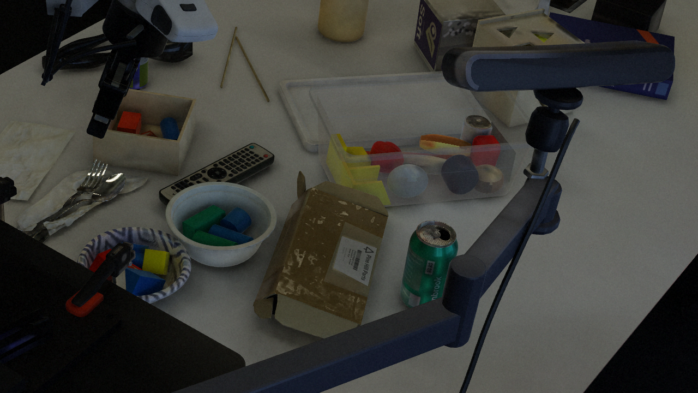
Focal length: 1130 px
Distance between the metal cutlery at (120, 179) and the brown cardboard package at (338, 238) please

0.36 m.

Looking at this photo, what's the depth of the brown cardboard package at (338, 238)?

1.58 m.

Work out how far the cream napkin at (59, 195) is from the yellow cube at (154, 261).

0.23 m.

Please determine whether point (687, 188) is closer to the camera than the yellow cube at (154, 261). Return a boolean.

False

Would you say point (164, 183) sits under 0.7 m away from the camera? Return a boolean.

False

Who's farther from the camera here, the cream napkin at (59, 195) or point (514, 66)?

The cream napkin at (59, 195).

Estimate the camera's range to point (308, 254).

1.53 m.

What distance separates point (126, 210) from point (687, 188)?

0.93 m.

